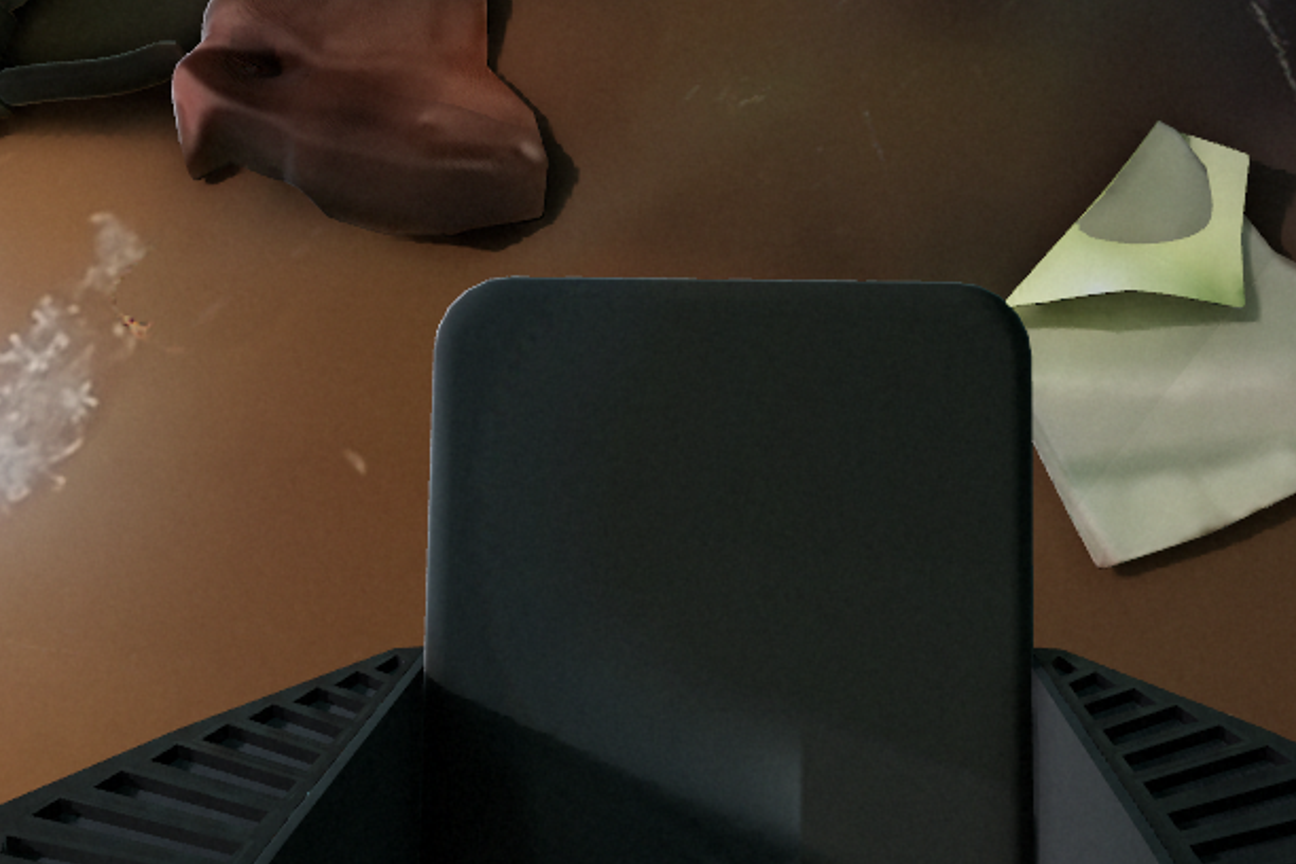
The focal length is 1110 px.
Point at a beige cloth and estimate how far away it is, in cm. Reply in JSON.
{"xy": [1235, 418], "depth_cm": 26.4}
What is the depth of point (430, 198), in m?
0.278
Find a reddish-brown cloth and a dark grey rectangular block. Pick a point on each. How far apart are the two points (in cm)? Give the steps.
Reddish-brown cloth: at (278, 77), depth ≈ 28.8 cm
Dark grey rectangular block: at (807, 570), depth ≈ 11.0 cm
Difference in the image plane ≈ 18.2 cm
Depth difference = 28.8 - 11.0 = 17.8 cm
Total distance = √(difference in the image plane² + depth difference²) = √(18.2² + 17.8²) = 25.5 cm
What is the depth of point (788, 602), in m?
0.110
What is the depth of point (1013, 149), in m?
0.278
